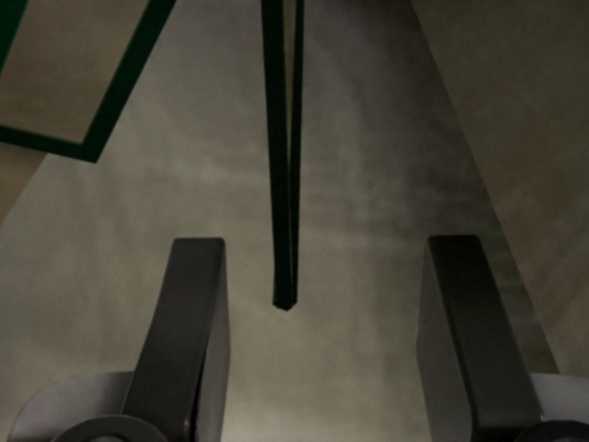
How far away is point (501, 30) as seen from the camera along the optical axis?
1.473 ft

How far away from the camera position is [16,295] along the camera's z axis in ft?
0.665

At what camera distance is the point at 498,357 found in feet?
0.282

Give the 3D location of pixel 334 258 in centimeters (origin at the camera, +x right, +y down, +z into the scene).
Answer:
(1.5, 1.4, 29.7)

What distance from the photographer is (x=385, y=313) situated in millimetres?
295

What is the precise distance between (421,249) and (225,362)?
237mm

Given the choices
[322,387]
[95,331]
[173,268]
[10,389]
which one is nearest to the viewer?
[173,268]

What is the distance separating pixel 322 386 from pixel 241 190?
7.8 centimetres

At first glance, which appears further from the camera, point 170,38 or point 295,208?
point 170,38

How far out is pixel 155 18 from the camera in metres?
0.094

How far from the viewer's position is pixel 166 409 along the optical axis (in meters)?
0.079

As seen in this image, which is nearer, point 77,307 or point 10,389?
point 10,389

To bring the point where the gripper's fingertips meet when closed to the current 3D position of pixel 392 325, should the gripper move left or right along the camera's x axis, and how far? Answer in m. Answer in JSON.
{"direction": "right", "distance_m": 0.031}

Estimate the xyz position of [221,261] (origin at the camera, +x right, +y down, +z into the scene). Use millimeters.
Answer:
(-10, 5, 105)

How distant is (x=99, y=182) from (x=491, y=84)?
10.44 inches

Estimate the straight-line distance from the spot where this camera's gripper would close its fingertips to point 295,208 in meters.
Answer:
0.030

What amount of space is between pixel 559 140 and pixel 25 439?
0.352 m

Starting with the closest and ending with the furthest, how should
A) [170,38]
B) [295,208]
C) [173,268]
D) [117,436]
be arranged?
[117,436], [173,268], [295,208], [170,38]

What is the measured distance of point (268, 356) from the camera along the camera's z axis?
244mm

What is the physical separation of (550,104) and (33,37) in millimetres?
347

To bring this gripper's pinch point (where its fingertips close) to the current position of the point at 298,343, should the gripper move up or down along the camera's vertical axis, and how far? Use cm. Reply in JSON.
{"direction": "down", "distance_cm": 2.8}

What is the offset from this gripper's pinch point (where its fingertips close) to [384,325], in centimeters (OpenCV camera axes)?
(2.8, 2.7, 17.4)

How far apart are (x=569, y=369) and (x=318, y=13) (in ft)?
0.715

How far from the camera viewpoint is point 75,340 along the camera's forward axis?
0.674ft

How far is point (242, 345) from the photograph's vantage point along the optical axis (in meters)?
0.240

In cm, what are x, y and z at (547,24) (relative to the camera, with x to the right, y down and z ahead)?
(13.2, -10.3, 42.1)

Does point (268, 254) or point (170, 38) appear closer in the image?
point (268, 254)
